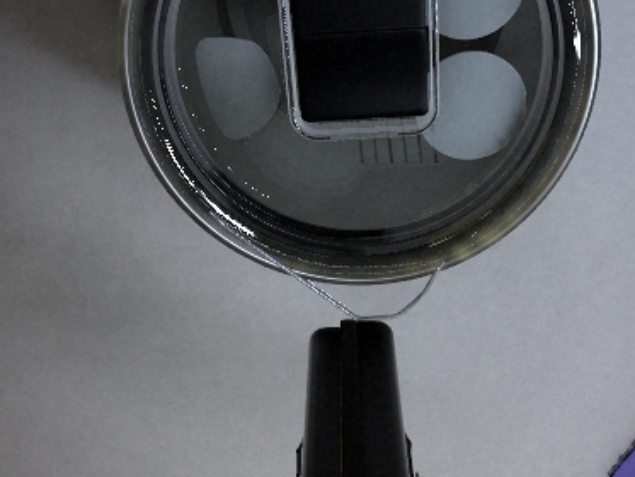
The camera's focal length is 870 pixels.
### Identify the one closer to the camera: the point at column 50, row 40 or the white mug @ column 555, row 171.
the white mug @ column 555, row 171

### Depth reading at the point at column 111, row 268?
around 28.9 cm

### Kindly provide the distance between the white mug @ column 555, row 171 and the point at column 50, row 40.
around 16.0 cm

